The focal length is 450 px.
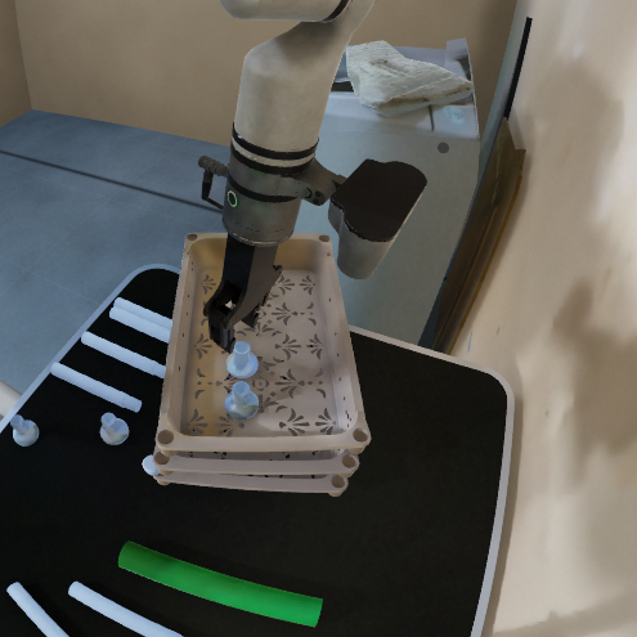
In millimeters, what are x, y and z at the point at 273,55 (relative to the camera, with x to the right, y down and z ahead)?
(-24, -148, 224)

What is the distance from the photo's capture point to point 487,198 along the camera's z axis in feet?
4.178

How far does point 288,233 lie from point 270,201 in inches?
1.66

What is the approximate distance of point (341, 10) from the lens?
20.3 centimetres

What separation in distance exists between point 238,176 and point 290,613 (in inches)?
14.99

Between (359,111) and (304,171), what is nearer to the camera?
(304,171)

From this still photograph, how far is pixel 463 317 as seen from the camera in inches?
45.65

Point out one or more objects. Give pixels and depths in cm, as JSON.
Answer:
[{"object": "white rod", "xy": [14, 588], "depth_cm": 32.8}, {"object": "brown board", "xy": [470, 268], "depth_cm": 127.4}, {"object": "beige cloth", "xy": [377, 64], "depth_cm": 95.3}]

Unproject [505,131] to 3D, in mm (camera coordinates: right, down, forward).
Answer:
(565, -534, 1180)

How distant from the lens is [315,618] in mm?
362

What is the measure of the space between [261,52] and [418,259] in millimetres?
940

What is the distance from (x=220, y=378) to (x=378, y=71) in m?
0.797

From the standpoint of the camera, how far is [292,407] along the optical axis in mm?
466

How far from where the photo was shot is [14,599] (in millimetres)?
323

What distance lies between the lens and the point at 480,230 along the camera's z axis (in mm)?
1256

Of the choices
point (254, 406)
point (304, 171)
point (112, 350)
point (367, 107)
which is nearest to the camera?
point (304, 171)

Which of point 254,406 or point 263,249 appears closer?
point 263,249

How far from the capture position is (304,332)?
0.535 meters
